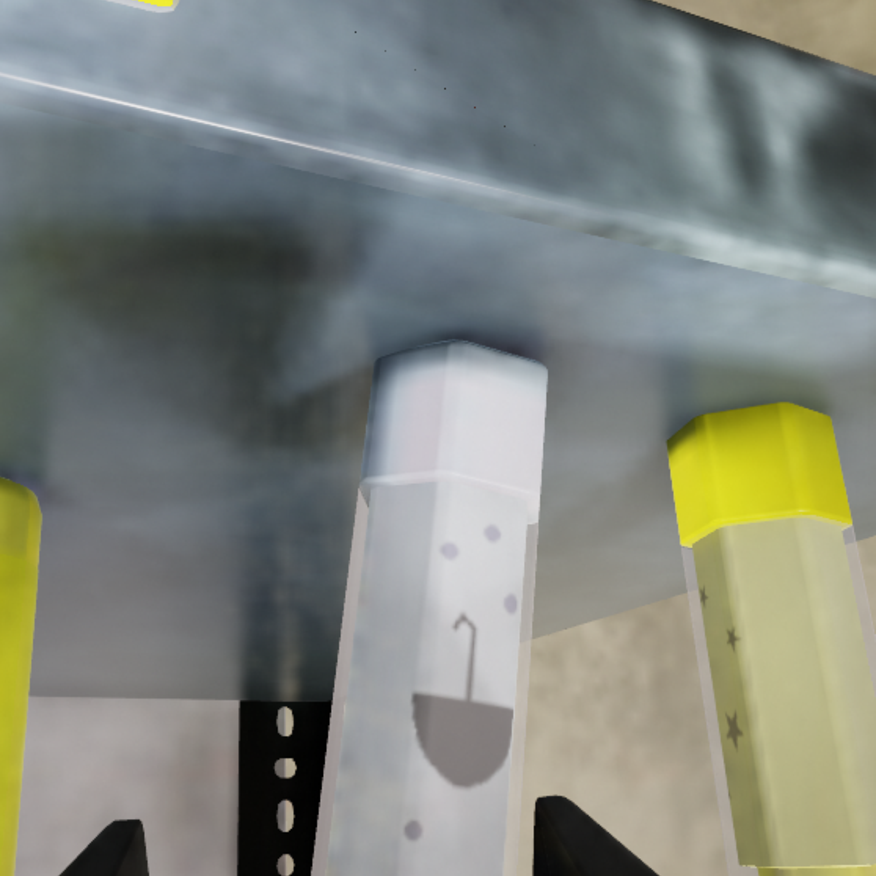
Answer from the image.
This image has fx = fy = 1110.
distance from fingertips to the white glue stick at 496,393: 52 mm
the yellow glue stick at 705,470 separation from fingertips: 74 mm
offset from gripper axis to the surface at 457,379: 14 mm right and 40 mm up
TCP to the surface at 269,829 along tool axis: 276 mm
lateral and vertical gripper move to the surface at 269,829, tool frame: 22 mm left and 236 mm down
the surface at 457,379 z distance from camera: 125 mm
